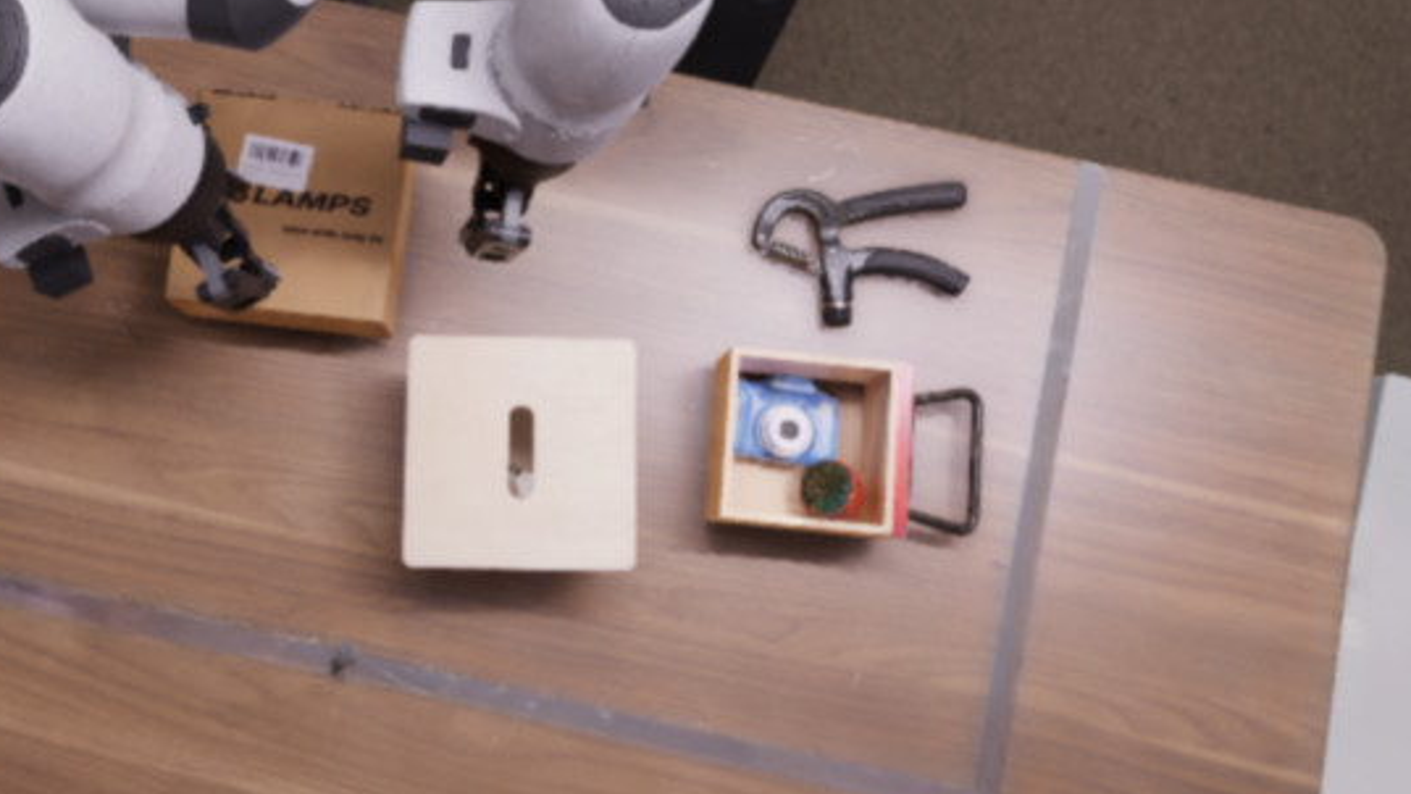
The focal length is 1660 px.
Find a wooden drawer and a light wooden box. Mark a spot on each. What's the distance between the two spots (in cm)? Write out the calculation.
Wooden drawer: at (771, 485), depth ≈ 117.4 cm
Light wooden box: at (458, 471), depth ≈ 107.5 cm
Difference across the image ≈ 22.2 cm
Depth difference = 117.4 − 107.5 = 9.9 cm
Distance = √(difference across the image² + depth difference²) = √(22.2² + 9.9²) = 24.3 cm
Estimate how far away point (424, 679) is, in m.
1.16
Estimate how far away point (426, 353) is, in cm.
109.2
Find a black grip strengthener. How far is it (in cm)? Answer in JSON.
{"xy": [868, 209], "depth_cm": 119.6}
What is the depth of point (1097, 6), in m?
2.15
